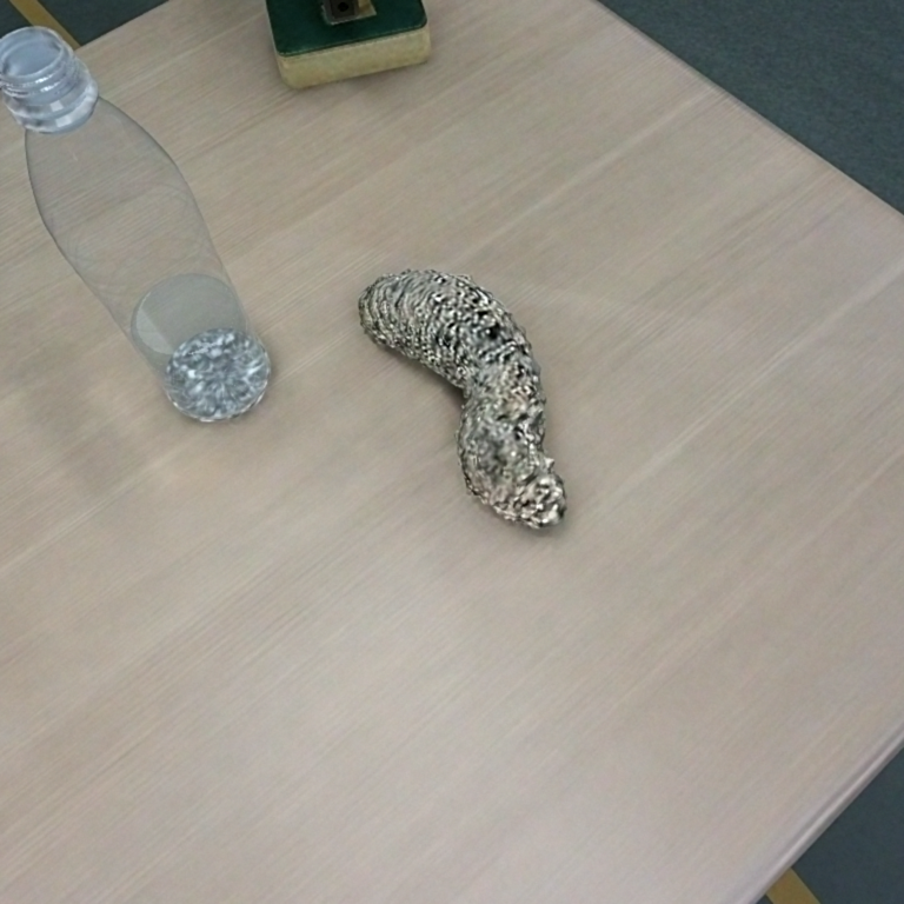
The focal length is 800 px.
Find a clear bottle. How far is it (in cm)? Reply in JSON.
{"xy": [125, 231], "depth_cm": 31.6}
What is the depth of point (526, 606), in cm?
40.7
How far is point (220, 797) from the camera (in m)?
0.375
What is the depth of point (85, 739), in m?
0.389
